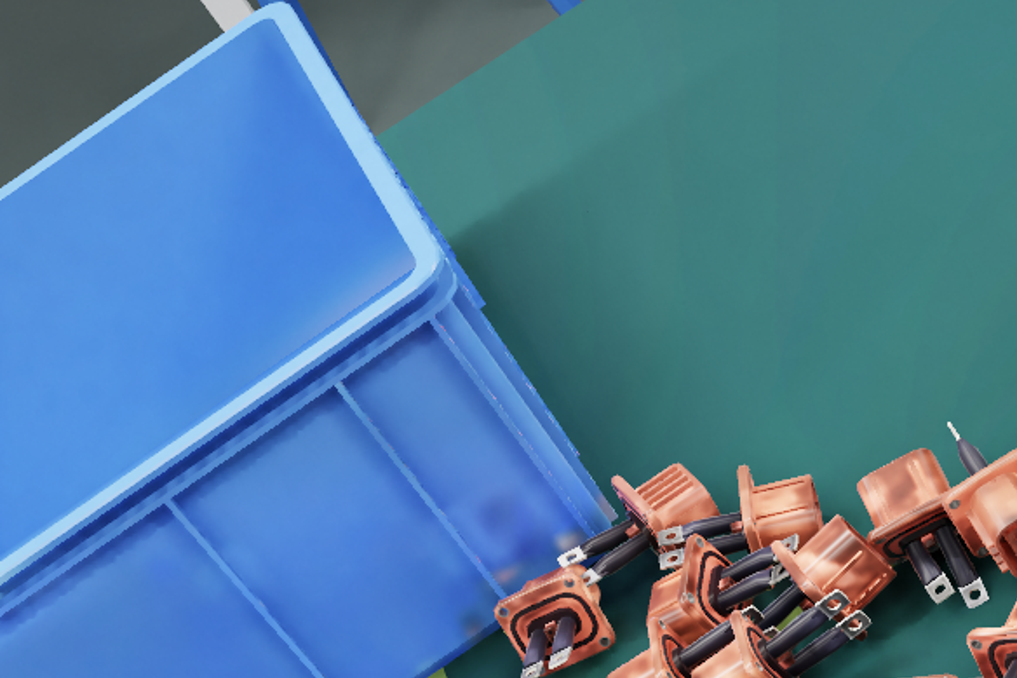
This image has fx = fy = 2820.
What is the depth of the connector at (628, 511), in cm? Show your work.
Physical span ≈ 3.4 cm
Edges: (614, 477), (644, 550)
Span in pixels = sqrt((644 - 614)^2 + (550 - 477)^2) = 79 px
Distance = focal length * physical span / span in pixels = 2820 * 3.4 / 79 = 121.4 cm
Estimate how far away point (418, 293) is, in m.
1.096
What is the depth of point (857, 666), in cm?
107.5
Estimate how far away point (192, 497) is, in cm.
111.8
